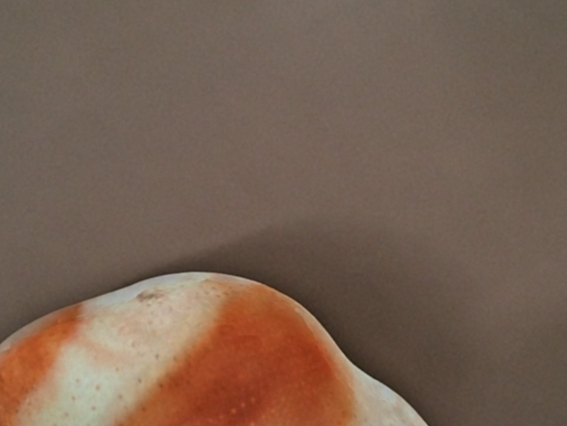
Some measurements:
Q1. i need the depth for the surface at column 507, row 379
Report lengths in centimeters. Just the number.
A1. 15.5

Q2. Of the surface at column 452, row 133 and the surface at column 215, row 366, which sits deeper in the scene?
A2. surface at column 452, row 133

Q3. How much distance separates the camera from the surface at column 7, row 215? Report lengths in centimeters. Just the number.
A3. 15.2

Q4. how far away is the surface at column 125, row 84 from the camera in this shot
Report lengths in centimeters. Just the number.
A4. 14.8

